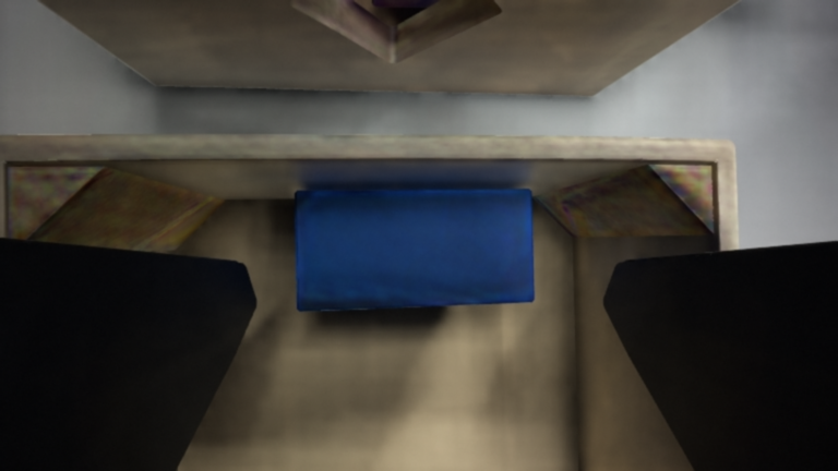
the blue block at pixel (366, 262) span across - 28 mm
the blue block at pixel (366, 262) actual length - 58 mm
